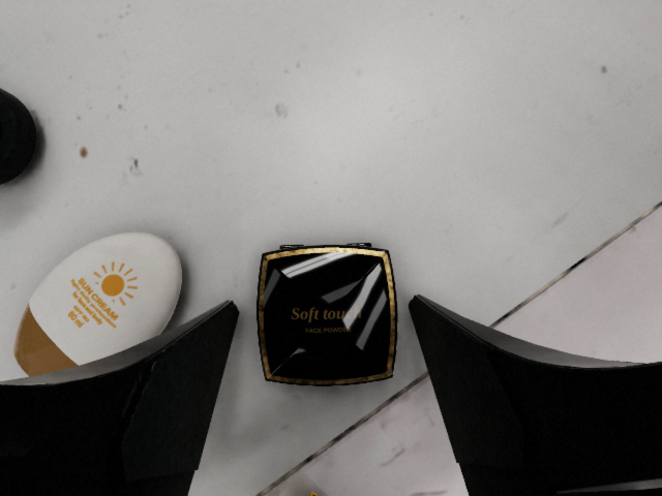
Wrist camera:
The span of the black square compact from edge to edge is 2.8 in.
